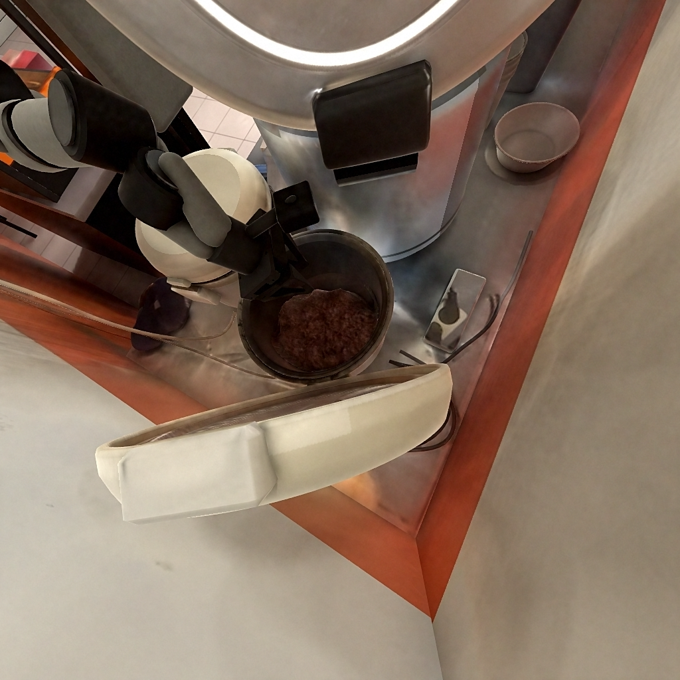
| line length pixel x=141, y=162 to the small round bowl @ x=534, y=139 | 80 cm |
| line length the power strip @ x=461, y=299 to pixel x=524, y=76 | 59 cm |
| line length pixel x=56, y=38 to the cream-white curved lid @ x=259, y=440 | 103 cm |
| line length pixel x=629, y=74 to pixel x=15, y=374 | 108 cm |
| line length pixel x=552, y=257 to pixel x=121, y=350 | 100 cm |
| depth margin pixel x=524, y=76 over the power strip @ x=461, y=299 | 9 cm |
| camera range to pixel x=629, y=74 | 42 cm |
